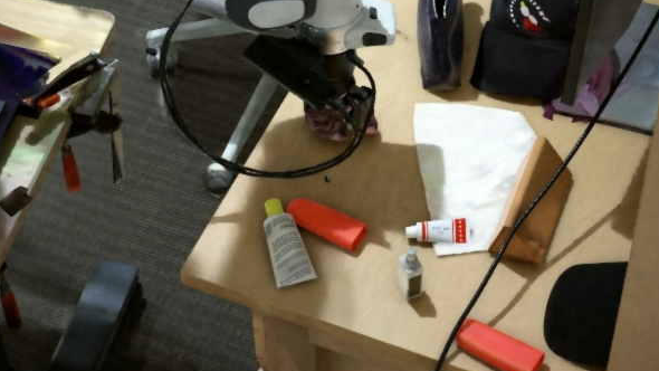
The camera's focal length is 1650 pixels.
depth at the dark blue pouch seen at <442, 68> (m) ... 2.3
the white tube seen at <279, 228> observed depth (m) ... 2.1
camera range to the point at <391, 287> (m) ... 2.1
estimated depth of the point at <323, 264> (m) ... 2.1
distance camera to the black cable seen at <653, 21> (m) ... 2.1
